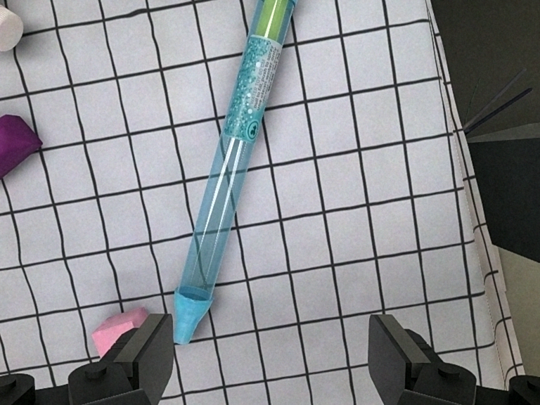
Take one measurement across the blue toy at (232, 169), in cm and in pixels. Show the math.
Actual span ≈ 2.8 cm
Opposite edges: (212, 164), (246, 174)
Apparent span = √((246 − 212)² + (174 − 164)²) = 35 px
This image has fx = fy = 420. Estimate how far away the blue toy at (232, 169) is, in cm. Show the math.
Distance = focal length × actual span / apparent span = 420 × 2.8 / 35 = 33.6 cm
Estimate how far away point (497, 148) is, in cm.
49.8
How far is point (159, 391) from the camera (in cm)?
12.8
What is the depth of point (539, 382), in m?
0.094
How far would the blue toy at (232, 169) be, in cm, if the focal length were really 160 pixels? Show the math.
Distance = focal length × actual span / apparent span = 160 × 2.8 / 35 = 12.8 cm
